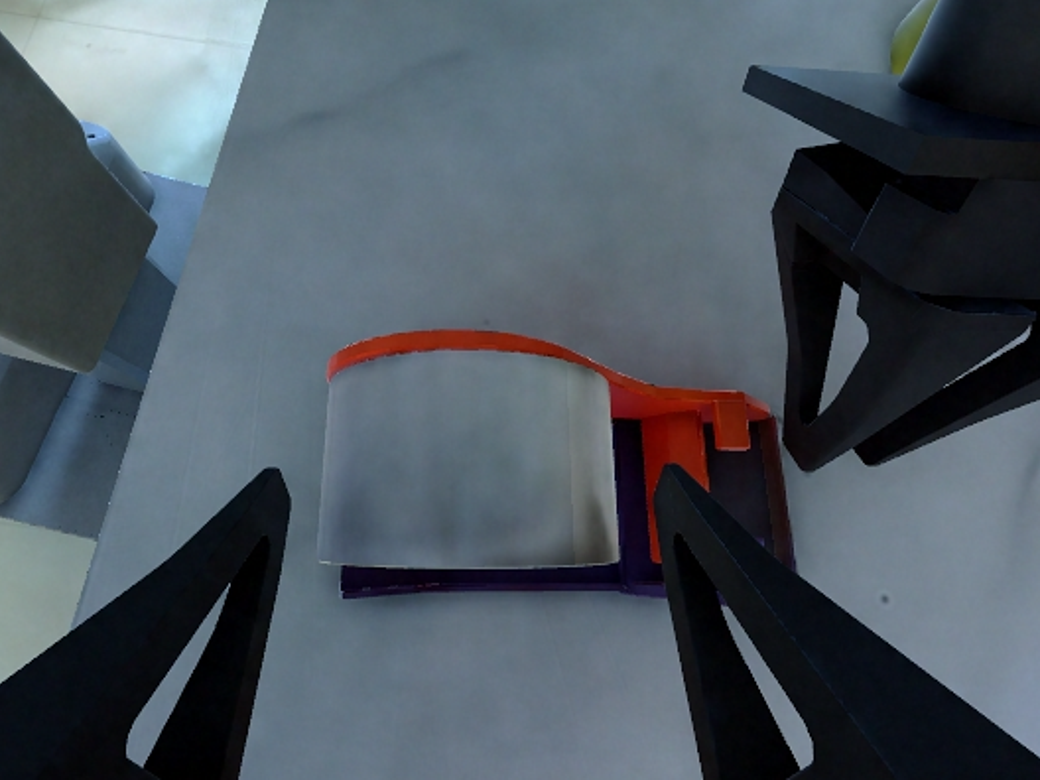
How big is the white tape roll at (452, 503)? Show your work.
Physical size ≈ 7.6 cm
Edges: (323, 458), (612, 458)
Apparent size = 612 − 323 = 289 px
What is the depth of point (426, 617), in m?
0.199
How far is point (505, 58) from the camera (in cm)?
26.7
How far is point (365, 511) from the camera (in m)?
0.128
